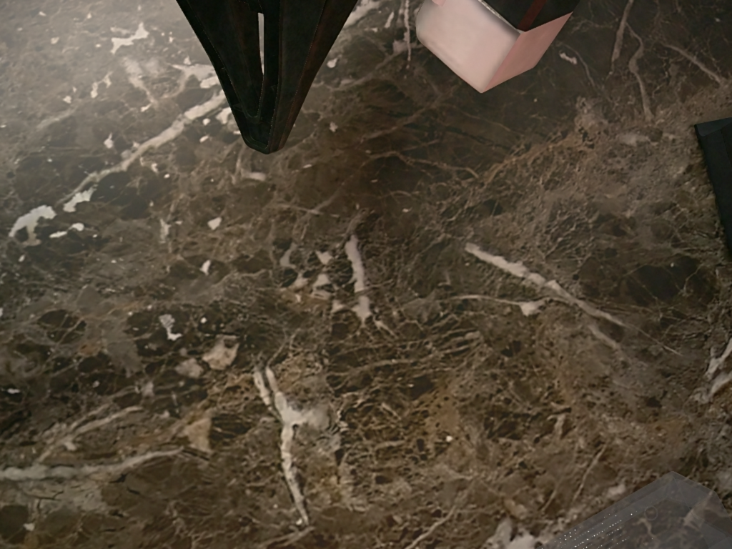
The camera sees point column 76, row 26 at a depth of 35.3 centimetres.
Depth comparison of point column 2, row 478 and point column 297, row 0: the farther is point column 2, row 478.
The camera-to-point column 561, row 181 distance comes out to 37.2 centimetres.
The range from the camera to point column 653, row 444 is 36.2 centimetres.
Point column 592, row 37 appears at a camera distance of 38.3 centimetres.
